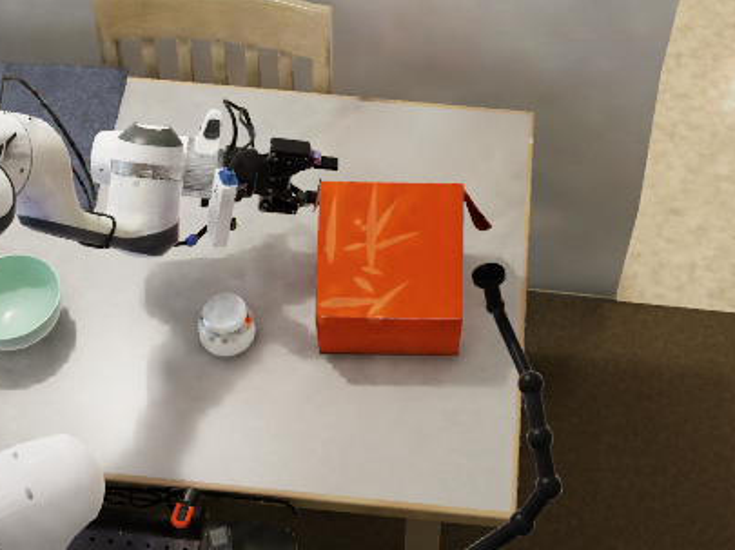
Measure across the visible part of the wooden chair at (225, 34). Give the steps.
Physical size ≈ 41.8 cm
Endpoints: (96, 24), (332, 44)
Size in the image = √((332 - 96)² + (44 - 24)²) = 237 px
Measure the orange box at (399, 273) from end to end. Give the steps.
Physical size ≈ 25.8 cm
Endpoints: (397, 355), (403, 183)
Size in the image = √((403 - 397)² + (355 - 183)²) = 172 px
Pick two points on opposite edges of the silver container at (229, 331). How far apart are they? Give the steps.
Physical size ≈ 7.9 cm
Endpoints: (200, 338), (253, 327)
Size in the image = √((253 - 200)² + (338 - 327)²) = 54 px
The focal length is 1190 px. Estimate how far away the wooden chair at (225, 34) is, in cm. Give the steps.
Depth = focal length × physical size / size in the image = 1190 × 41.8 / 237 = 209.9 cm
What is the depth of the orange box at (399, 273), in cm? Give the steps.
Depth = focal length × physical size / size in the image = 1190 × 25.8 / 172 = 178.5 cm
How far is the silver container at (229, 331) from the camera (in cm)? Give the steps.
Depth = focal length × physical size / size in the image = 1190 × 7.9 / 54 = 174.1 cm
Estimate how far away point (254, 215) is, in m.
1.94
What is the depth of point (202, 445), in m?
1.68
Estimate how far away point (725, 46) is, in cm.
329.9
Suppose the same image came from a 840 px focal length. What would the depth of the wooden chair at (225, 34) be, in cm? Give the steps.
Depth = focal length × physical size / size in the image = 840 × 41.8 / 237 = 148.2 cm
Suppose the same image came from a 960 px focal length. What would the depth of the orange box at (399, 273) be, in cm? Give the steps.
Depth = focal length × physical size / size in the image = 960 × 25.8 / 172 = 144.0 cm
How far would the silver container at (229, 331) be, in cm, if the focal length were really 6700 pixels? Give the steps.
Depth = focal length × physical size / size in the image = 6700 × 7.9 / 54 = 980.2 cm
